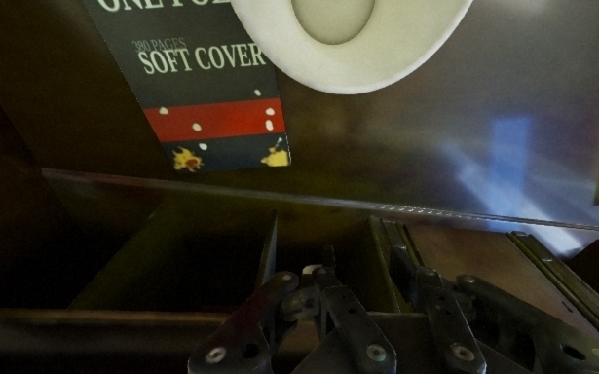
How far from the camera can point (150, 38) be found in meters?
0.162

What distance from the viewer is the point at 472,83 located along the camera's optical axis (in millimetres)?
180

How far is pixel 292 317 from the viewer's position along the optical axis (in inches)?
4.28

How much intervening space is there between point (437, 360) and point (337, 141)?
190 millimetres

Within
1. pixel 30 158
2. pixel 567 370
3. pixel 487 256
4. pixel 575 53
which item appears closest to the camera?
pixel 567 370

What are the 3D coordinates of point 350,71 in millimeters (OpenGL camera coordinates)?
(28, 59, -110)

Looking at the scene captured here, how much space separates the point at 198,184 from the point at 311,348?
206 millimetres

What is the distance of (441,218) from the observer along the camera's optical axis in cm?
26.6

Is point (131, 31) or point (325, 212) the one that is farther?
point (325, 212)

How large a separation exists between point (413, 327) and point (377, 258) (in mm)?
156

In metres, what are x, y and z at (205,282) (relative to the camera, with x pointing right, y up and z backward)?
(-0.145, -0.156, -0.374)

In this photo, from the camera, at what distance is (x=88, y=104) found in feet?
0.736

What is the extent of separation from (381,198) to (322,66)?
0.616 ft

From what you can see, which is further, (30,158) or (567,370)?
(30,158)

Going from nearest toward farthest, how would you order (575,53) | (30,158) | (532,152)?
(575,53)
(532,152)
(30,158)

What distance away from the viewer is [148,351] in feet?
0.650

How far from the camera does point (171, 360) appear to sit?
21.1 cm

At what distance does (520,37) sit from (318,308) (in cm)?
25.8

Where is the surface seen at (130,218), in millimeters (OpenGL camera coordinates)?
(-201, -40, -299)

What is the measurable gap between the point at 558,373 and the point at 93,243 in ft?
1.455

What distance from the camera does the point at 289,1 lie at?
155 millimetres

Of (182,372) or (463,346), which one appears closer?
(463,346)

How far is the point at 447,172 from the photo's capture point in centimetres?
23.2
